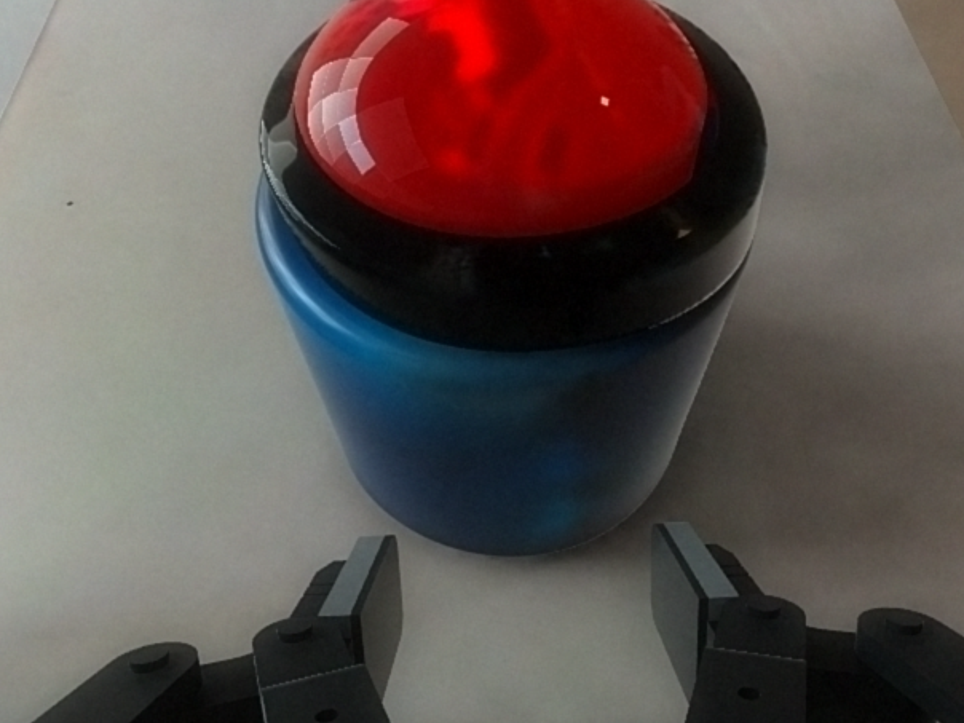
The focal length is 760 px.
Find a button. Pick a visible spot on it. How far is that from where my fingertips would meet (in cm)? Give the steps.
Where the fingertips would meet: at (527, 579), depth ≈ 15.5 cm
Button: at (535, 149), depth ≈ 12.5 cm
Ahead = object depth - fingertip depth = 12.5 - 15.5 = -3.0 cm
Right of the fingertips ≈ 0.2 cm
Down from the fingertips ≈ -7.5 cm
Total distance = sqrt(ahead^2 + right^2 + down^2) = sqrt((-3.0)^2 + 0.2^2 + (-7.5)^2) = 8.1 cm
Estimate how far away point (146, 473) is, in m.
0.224
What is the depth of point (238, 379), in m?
0.242
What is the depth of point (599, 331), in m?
0.139
